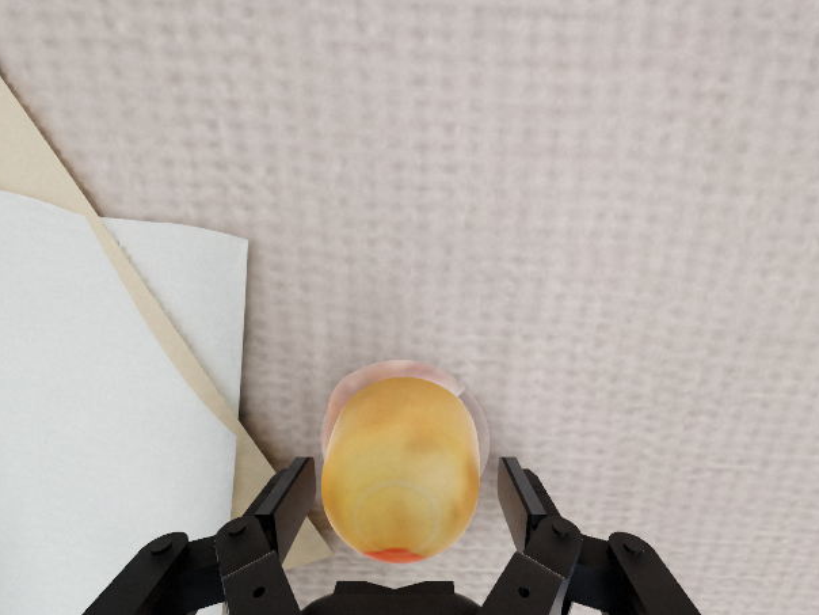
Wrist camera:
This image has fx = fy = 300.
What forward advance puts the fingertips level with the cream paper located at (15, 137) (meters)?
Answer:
0.012 m
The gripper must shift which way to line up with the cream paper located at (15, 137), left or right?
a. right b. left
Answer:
b
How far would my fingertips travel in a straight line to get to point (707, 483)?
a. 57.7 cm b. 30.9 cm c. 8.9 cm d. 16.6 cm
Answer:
d
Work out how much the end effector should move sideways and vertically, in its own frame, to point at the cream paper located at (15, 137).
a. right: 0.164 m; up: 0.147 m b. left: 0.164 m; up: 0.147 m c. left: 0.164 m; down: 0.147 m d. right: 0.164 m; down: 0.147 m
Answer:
b
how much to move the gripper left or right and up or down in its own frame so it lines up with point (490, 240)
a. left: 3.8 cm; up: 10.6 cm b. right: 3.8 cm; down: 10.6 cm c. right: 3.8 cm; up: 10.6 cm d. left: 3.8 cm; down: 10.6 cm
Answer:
c
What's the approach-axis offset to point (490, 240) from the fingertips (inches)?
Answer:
0.5 in
